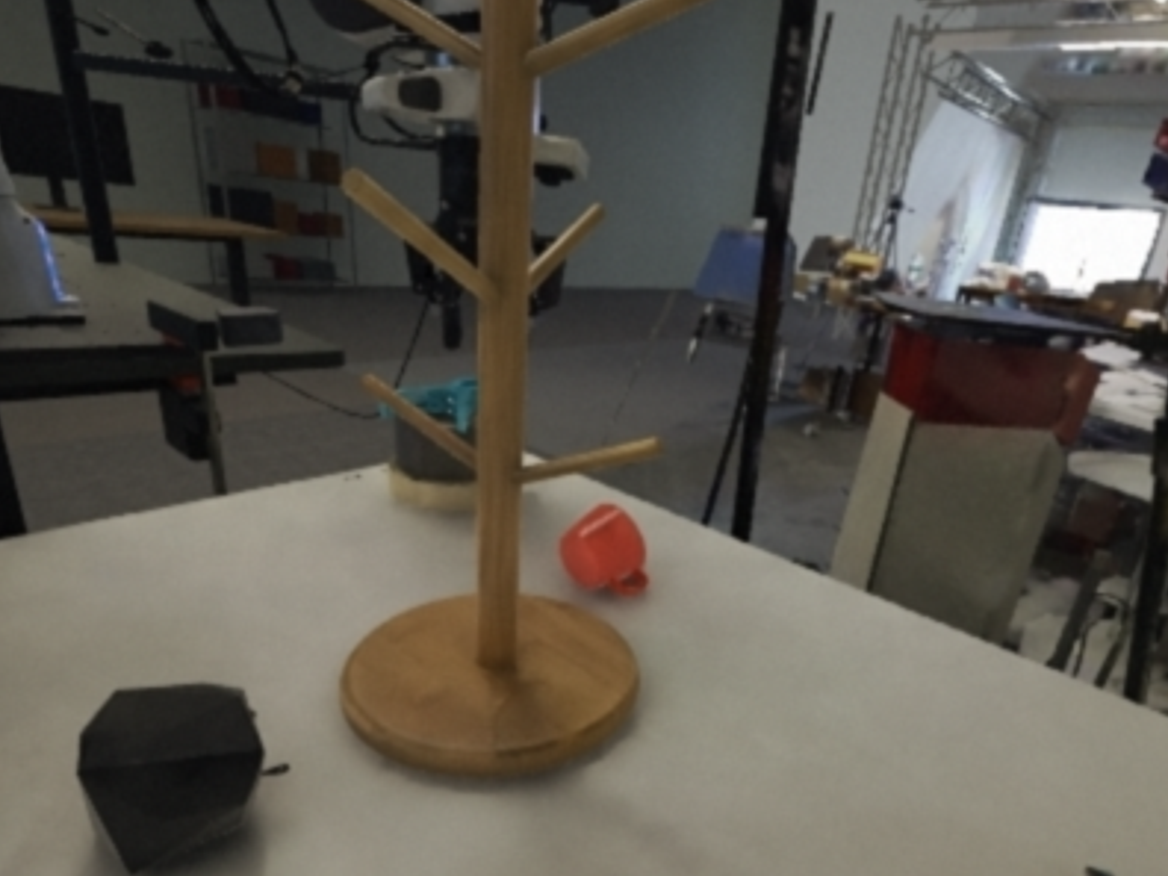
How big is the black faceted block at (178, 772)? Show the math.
Physical size ≈ 6.9 cm
Endpoints: (139, 687), (209, 837)
Apparent size = √((209 − 139)² + (837 − 687)²) = 166 px
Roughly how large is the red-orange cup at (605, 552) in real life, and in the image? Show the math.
Physical size ≈ 6.8 cm
Endpoints: (578, 519), (637, 592)
Apparent size = √((637 − 578)² + (592 − 519)²) = 94 px
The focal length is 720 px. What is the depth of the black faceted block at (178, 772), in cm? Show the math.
Depth = focal length × physical size / apparent size = 720 × 6.9 / 166 = 29.9 cm
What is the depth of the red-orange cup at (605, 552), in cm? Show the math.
Depth = focal length × physical size / apparent size = 720 × 6.8 / 94 = 52.1 cm
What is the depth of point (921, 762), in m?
0.398
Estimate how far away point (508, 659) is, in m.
0.406
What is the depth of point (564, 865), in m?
0.308
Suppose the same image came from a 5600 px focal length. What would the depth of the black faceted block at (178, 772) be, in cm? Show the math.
Depth = focal length × physical size / apparent size = 5600 × 6.9 / 166 = 232.8 cm
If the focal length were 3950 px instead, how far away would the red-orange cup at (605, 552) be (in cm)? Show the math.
Depth = focal length × physical size / apparent size = 3950 × 6.8 / 94 = 285.7 cm
